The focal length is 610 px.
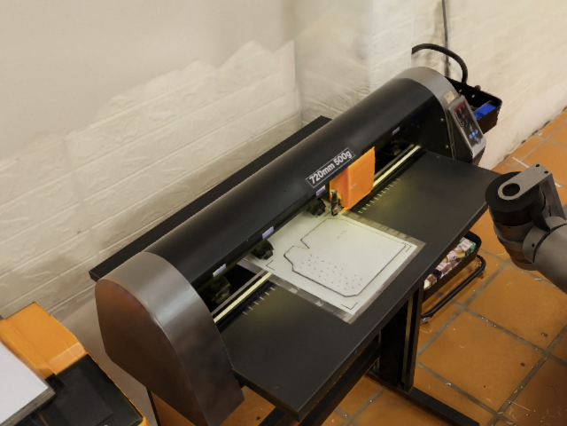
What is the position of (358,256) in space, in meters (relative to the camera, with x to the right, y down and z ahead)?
(0.135, 0.079, 1.109)

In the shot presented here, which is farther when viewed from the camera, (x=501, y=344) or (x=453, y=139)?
(x=501, y=344)

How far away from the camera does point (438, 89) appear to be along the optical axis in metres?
1.322

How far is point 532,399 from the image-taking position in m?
1.919

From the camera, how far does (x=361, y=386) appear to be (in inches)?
78.56

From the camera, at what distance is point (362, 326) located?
984mm

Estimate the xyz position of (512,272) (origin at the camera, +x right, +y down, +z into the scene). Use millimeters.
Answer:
(885, 228, 2376)

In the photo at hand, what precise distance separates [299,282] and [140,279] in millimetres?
307

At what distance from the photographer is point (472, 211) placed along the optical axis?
120.4 cm

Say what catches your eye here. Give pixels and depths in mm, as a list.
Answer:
- dark grey cutting machine (173, 290): 868 mm
- white sheet (280, 241): 1160 mm

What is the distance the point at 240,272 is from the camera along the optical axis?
1103 mm

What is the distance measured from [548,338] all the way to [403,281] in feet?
4.264

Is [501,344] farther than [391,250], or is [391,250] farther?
[501,344]

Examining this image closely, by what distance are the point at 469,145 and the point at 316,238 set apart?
0.427m

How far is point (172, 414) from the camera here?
109.0 centimetres

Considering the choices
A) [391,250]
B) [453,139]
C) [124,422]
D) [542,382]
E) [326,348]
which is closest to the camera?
[124,422]

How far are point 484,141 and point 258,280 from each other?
2.059ft

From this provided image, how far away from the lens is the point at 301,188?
1.047 meters
